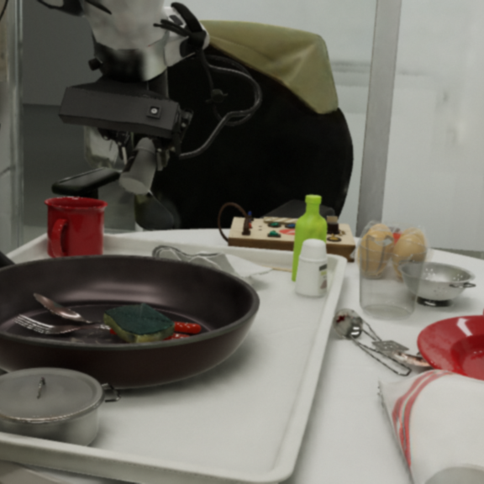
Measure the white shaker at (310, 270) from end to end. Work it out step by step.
Actual size ~ 7.6 cm
Opposite edges: (310, 238), (310, 298)
Size in pixels = 298 - 238 = 60 px
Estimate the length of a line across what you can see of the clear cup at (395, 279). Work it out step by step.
Actual size ~ 7.3 cm
Opposite edges: (359, 271), (420, 285)
Size in pixels = sqrt((420 - 359)**2 + (285 - 271)**2) = 63 px
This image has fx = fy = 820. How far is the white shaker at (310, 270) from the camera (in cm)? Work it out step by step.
Distance from the camera = focal length * actual size / size in pixels = 820 * 7.6 / 60 = 103.9 cm
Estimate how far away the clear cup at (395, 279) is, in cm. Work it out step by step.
Distance from the camera = focal length * actual size / size in pixels = 820 * 7.3 / 63 = 95.0 cm
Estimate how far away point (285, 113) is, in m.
2.000
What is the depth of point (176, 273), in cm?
98.3
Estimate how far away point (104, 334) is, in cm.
87.8
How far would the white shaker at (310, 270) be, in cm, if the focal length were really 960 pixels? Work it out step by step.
Distance from the camera = focal length * actual size / size in pixels = 960 * 7.6 / 60 = 121.6 cm
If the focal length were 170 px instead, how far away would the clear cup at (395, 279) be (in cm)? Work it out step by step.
Distance from the camera = focal length * actual size / size in pixels = 170 * 7.3 / 63 = 19.7 cm
